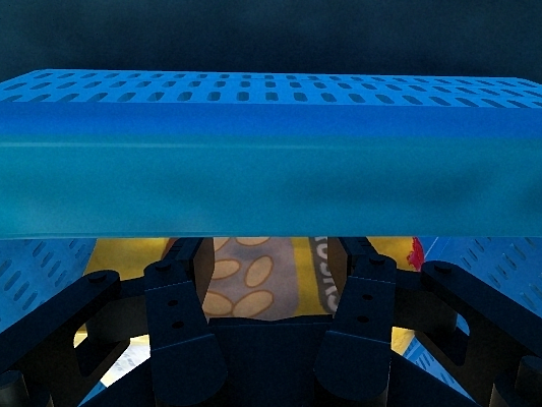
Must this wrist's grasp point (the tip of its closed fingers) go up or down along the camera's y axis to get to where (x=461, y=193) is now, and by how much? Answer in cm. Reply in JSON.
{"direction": "up", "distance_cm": 2.0}

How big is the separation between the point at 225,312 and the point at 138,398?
9.5 cm

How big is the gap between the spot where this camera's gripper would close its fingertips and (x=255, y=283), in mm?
26

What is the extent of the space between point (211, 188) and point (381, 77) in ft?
0.335

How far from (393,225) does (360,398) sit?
0.027 m

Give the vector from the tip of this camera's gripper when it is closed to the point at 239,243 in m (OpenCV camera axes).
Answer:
(-0.017, 0.003, 0.033)

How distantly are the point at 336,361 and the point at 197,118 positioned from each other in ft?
0.152

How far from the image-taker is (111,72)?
0.121 meters

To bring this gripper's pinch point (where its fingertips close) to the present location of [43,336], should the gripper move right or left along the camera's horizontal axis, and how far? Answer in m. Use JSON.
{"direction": "left", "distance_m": 0.052}

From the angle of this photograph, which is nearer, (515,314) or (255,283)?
(515,314)

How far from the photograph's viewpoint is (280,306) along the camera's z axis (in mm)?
160

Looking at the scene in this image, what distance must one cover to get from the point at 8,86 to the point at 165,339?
0.088m

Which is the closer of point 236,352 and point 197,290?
point 236,352

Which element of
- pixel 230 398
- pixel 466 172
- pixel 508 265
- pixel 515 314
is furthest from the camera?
pixel 508 265

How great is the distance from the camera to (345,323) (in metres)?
0.073

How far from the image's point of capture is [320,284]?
0.552 feet

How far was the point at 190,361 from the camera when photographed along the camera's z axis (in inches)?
2.36

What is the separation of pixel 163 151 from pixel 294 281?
142 mm

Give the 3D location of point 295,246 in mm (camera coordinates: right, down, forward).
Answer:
(13, 23, 183)

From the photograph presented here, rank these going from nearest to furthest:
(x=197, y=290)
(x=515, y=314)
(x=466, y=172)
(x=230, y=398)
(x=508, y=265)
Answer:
(x=466, y=172) → (x=230, y=398) → (x=515, y=314) → (x=197, y=290) → (x=508, y=265)

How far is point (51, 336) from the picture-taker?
3.17 inches

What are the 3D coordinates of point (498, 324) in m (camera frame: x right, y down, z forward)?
(0.052, 0.028, 0.079)

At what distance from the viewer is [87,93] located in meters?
0.093

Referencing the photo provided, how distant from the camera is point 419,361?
248 millimetres

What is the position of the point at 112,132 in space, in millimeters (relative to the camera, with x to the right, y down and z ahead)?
(-17, -7, 36)

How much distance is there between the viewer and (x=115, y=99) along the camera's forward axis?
8.7 cm

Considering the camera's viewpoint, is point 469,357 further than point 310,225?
Yes
